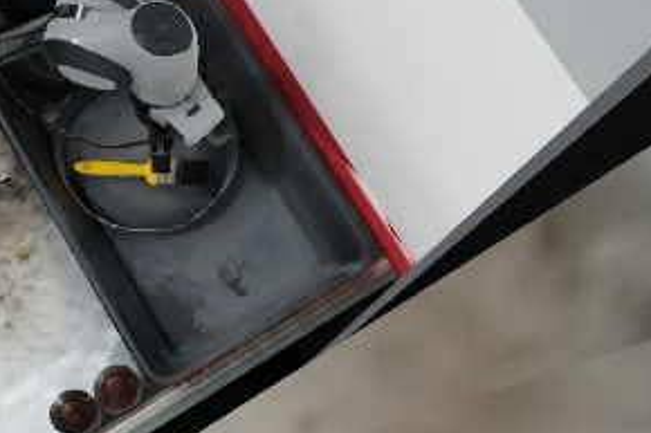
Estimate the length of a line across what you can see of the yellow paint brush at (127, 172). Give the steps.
Real span ≈ 20.6 cm
Edge pixels: (76, 172), (208, 172)
Span in the image = 208 − 76 = 132 px
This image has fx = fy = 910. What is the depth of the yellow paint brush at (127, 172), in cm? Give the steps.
Depth = focal length × real span ÷ span in the image = 910 × 20.6 ÷ 132 = 142.0 cm
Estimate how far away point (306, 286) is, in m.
1.445
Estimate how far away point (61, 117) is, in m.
1.447
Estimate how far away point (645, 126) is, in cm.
282.7
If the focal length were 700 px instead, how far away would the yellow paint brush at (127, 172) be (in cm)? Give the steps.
Depth = focal length × real span ÷ span in the image = 700 × 20.6 ÷ 132 = 109.2 cm
